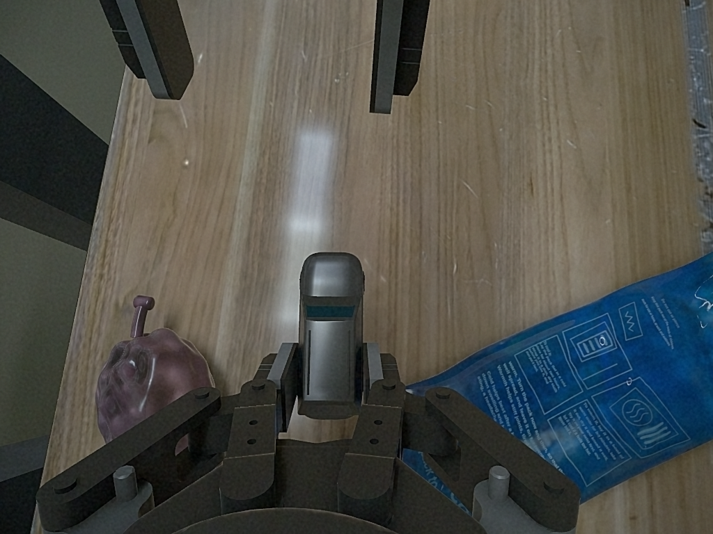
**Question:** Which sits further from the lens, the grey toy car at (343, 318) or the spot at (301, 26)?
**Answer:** the spot at (301, 26)

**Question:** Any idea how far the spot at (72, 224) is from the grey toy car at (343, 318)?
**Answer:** 27.8in

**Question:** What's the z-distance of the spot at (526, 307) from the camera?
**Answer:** 13.1in

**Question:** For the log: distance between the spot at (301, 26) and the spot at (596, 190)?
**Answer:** 10.7in

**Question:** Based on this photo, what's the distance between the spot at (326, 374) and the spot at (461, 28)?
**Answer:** 12.8in

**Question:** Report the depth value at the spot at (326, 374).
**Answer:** 7.4in

